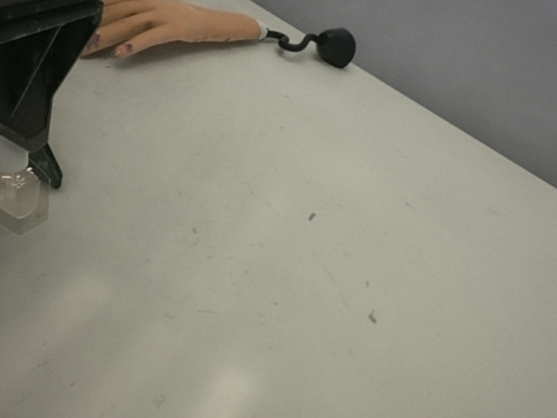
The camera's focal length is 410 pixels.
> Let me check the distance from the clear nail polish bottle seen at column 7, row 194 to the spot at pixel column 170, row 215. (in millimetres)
92 millimetres
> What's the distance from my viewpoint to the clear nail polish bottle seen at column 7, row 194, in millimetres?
199 millimetres
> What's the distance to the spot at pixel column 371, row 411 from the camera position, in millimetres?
221 millimetres
